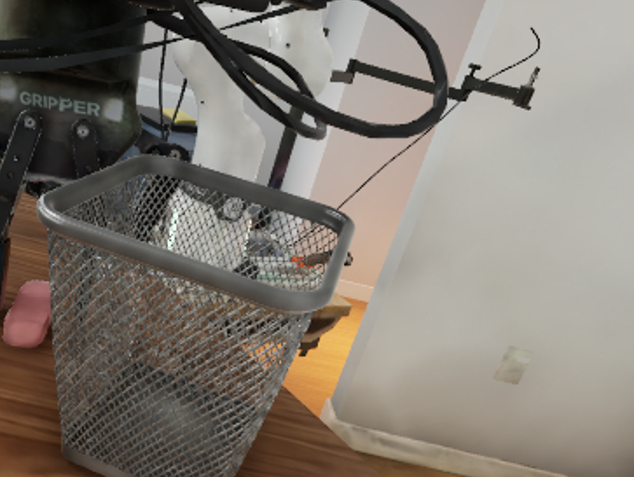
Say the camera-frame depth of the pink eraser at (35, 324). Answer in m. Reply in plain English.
The distance between the camera and the pink eraser at (35, 324) comes out to 0.28 m.

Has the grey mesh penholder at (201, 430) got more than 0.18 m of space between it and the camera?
Yep

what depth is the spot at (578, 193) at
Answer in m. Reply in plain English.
The camera depth at the spot at (578, 193) is 1.84 m.

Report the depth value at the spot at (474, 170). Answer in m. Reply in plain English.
From the viewpoint of this photo, the spot at (474, 170) is 1.76 m away.

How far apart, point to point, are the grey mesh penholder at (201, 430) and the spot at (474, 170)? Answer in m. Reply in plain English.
As the crow flies, the grey mesh penholder at (201, 430) to the spot at (474, 170) is 1.60 m.

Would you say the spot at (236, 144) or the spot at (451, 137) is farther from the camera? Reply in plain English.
In this photo, of the spot at (236, 144) and the spot at (451, 137), the more distant one is the spot at (451, 137).

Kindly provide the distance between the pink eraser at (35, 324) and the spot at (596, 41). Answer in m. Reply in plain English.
As the crow flies, the pink eraser at (35, 324) to the spot at (596, 41) is 1.73 m.

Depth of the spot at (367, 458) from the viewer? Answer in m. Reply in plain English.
From the lens, the spot at (367, 458) is about 2.00 m away.

